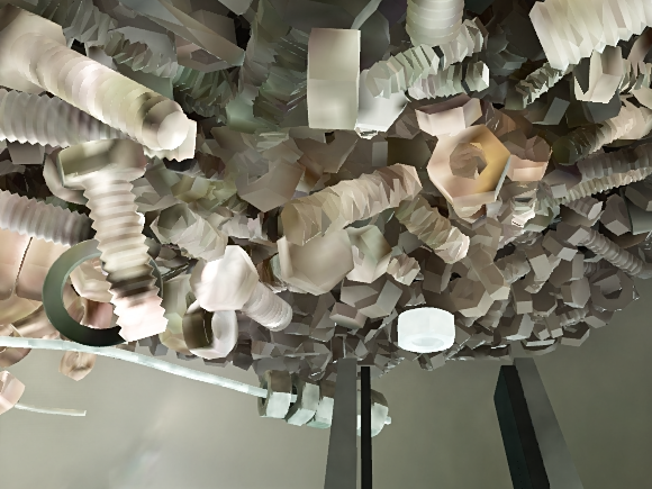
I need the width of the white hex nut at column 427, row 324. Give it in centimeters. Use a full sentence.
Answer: The physical width of the white hex nut at column 427, row 324 comes out to 1.4 cm.
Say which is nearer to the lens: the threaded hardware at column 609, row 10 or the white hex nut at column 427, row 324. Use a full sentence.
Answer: Of the two, the threaded hardware at column 609, row 10 and the white hex nut at column 427, row 324, the one nearest the camera is the threaded hardware.
